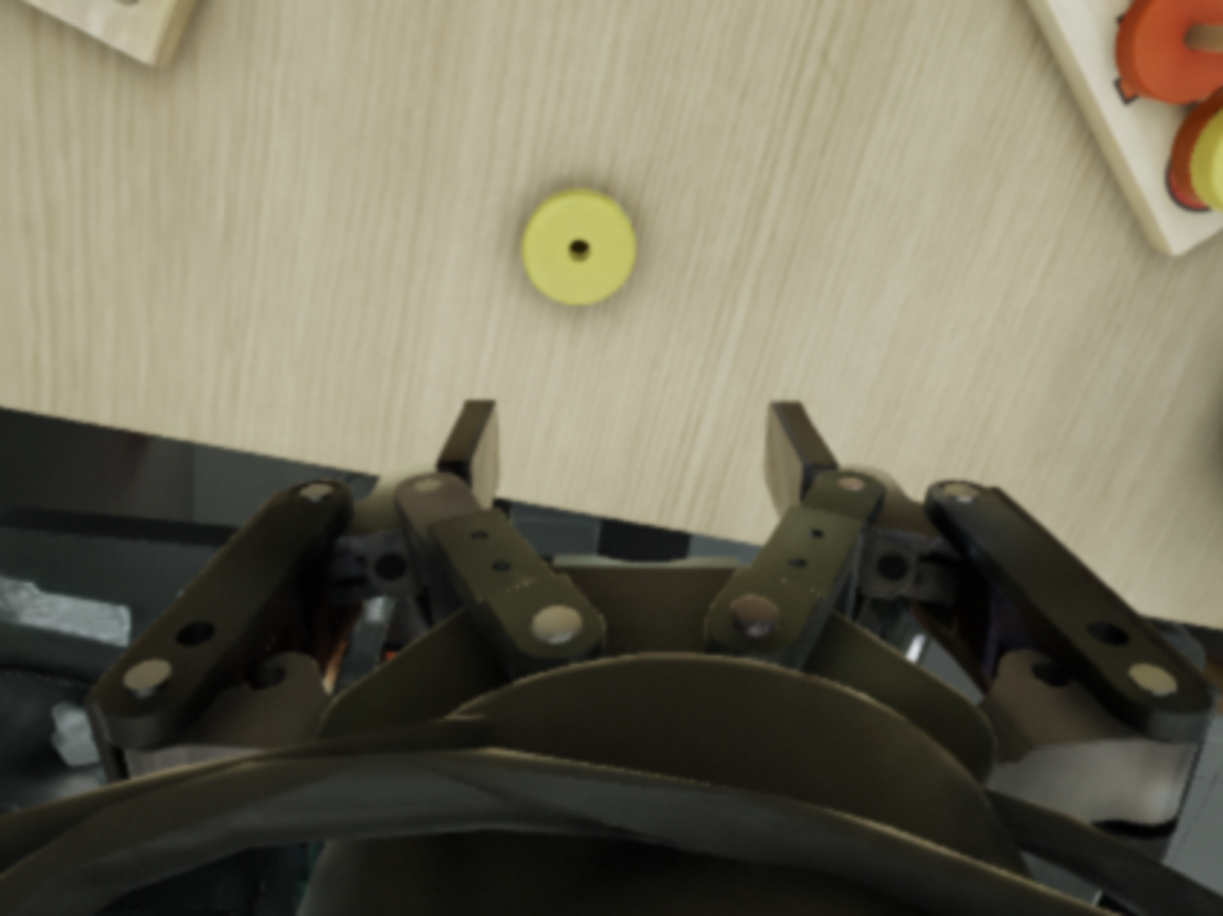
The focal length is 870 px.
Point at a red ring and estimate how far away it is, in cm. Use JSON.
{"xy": [1180, 68], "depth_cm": 25.5}
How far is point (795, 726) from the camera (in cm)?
7.1
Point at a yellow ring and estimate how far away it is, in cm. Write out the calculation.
Location: (610, 242)
Opposite edges: (578, 188), (578, 303)
Span in the image = 303 - 188 = 115 px
True span ≈ 3.7 cm
Distance = focal length * true span / span in the image = 870 * 3.7 / 115 = 28.0 cm
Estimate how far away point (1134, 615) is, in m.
0.121
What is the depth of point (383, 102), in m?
0.270
